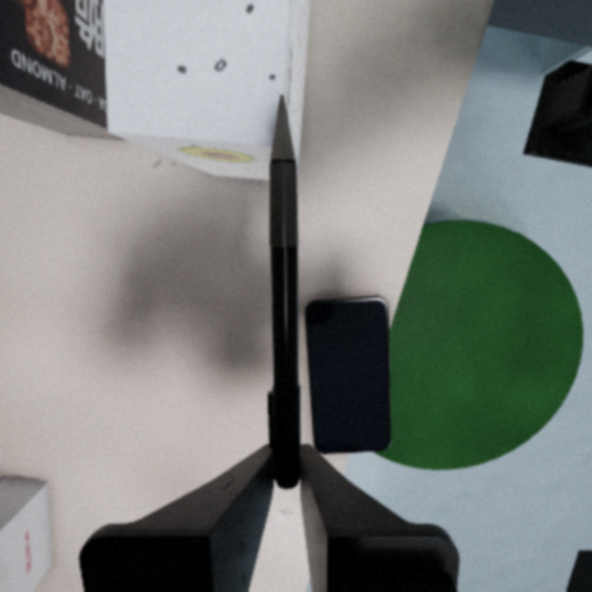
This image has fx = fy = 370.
(1) Tell me the sideways offset of the black phone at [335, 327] relative to the end effector. Give it in m. Round it.
Solution: 0.03m right to line up with the black phone.
(2) what depth is the black phone at
Give it in m. Round it.
Solution: Roughly 0.32m from the viewpoint.
